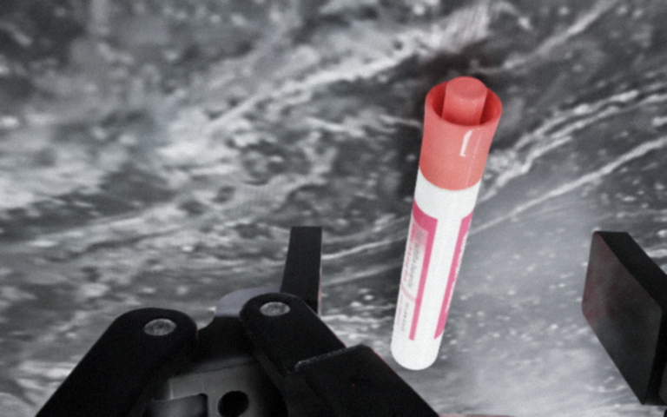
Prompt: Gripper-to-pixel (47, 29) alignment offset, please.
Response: Move 3.8 inches to the left and 2.0 inches up.

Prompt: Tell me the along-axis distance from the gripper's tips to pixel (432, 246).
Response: I'd say 1.2 inches.

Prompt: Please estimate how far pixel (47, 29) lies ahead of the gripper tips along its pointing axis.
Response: Pixel (47, 29): 0.9 inches.

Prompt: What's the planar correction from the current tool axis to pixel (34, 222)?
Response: To center pixel (34, 222) on the tool axis, the gripper moves 4.8 inches to the left and 0.5 inches down.

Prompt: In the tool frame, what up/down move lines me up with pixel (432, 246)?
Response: The gripper's vertical error to pixel (432, 246), expressed in its own frame, is 0.4 inches down.

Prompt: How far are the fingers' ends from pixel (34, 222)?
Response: About 5.3 inches straight-line.

